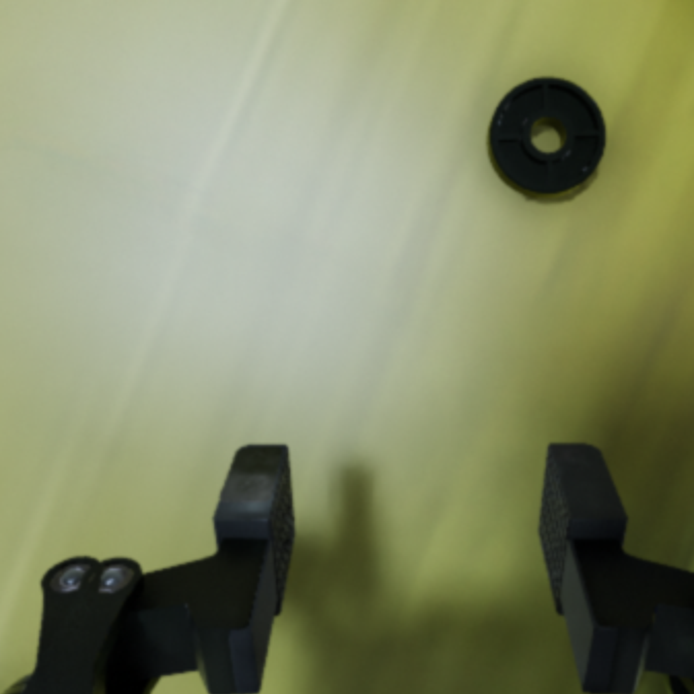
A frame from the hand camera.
hey which is further back, point (563, 83) or point (233, 637)
point (563, 83)
For this image, determine the depth of point (569, 519). In inches, please. A rough figure will do. Leave out the unit.
4
How far does the camera sit from point (657, 647) in inches? A rough figure will do. Leave out the unit.
4
What's the straight distance from point (563, 83) over to point (569, 519) in inches? A rough figure will do. Leave out the unit.
4
